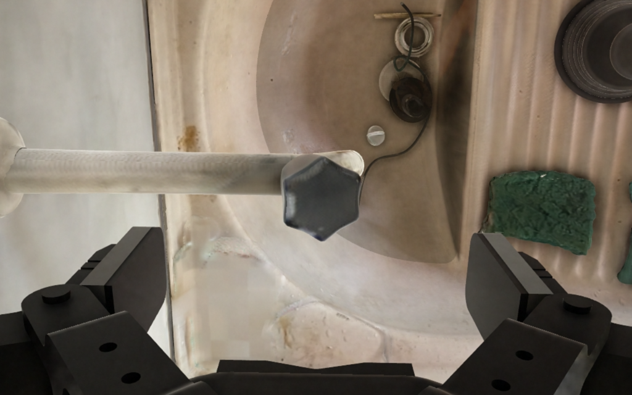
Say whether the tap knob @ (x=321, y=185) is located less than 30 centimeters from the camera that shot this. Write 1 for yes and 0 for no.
1
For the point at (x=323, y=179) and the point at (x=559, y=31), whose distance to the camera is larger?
the point at (x=559, y=31)
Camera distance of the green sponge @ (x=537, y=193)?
58.4 centimeters
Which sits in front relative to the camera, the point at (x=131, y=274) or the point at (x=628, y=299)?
the point at (x=131, y=274)
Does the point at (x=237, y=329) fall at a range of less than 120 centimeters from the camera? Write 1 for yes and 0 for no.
1
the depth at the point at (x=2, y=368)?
9.9 centimeters
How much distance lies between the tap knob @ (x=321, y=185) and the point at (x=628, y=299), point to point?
52.7 centimeters
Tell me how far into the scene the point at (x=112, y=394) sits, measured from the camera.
7.0 centimeters
